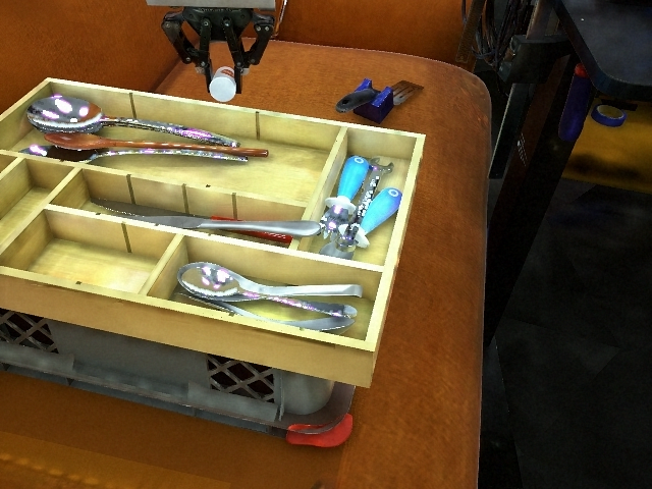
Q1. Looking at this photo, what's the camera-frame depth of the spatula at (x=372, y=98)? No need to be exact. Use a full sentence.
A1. The spatula at (x=372, y=98) sits 37 inches from the camera.

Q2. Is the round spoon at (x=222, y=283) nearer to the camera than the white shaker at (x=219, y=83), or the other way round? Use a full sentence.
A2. For the white shaker at (x=219, y=83) versus the round spoon at (x=222, y=283), closer to the camera is the round spoon.

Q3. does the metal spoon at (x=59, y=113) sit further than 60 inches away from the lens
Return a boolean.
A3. false

